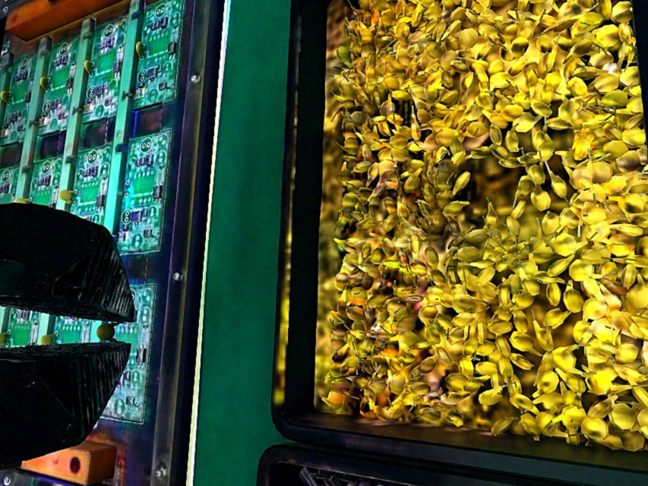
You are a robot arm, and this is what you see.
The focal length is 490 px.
Identify whichever of the green circuit board at (134,231) and the surface at (242,164) lies farther from the camera.
the green circuit board at (134,231)
closer one? the surface at (13,126) / the surface at (633,17)
the surface at (633,17)
What distance separates the green circuit board at (134,231) from the surface at (72,223) (cm)?
13.2 centimetres
whether the surface at (72,223) is farther from the viewer than the surface at (150,469)
Yes or no?
no
Report the depth value at the surface at (102,298). I need it in cm.
15.2 centimetres
Estimate the true distance between the surface at (242,164) and the surface at (102,298). I need it in cm.
9.1 centimetres
